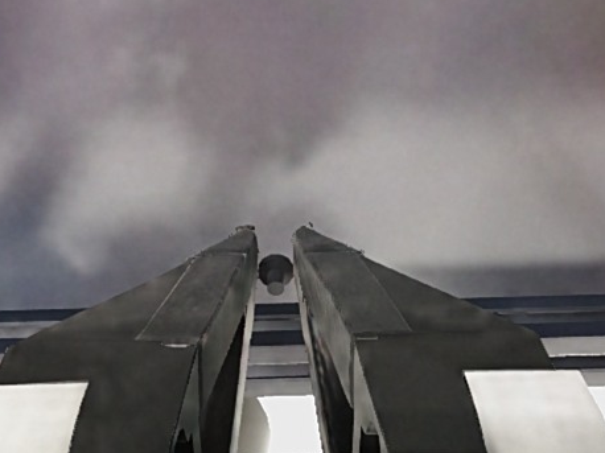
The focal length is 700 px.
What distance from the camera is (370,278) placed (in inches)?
4.73

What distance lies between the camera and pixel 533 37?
17.3 centimetres

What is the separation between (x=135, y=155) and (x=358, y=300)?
0.318 feet

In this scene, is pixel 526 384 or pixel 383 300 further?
pixel 383 300

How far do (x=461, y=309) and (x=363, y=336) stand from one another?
0.063ft

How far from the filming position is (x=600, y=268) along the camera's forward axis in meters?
0.210

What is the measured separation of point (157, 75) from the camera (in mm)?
173

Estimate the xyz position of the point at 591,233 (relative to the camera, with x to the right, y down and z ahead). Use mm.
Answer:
(83, 2, 203)

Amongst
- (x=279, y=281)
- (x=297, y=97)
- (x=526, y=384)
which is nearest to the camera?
(x=526, y=384)

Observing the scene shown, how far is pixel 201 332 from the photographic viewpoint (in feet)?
0.318

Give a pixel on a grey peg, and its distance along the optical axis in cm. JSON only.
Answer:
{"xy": [274, 274], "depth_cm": 15.9}

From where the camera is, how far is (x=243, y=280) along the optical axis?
0.138 m

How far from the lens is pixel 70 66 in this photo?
6.71 inches

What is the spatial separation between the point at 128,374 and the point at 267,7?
0.347 feet

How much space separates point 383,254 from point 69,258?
0.090 metres

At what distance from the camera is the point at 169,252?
200 mm

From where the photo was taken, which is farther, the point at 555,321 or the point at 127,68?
the point at 555,321

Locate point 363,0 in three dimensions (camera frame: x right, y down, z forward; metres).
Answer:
(0.014, -0.053, 0.166)
